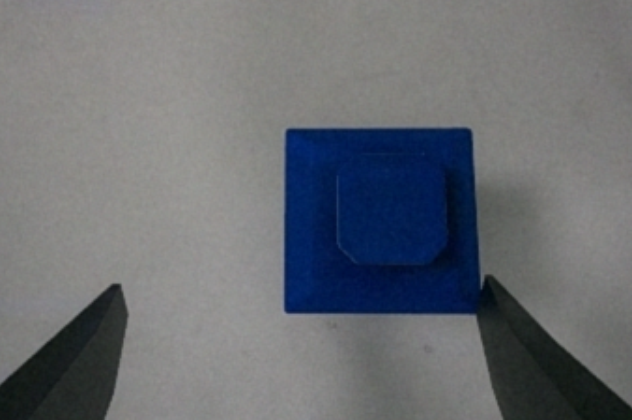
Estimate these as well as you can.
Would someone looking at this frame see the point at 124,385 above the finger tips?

No.

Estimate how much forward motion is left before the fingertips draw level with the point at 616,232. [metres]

0.072 metres.

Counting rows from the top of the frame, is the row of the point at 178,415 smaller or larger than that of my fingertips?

Larger.

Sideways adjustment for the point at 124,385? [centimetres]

Left 6.2 centimetres.

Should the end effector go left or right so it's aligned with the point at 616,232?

Right.

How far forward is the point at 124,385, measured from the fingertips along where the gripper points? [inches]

1.4 inches.

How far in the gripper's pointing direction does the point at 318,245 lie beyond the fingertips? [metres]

0.013 metres.

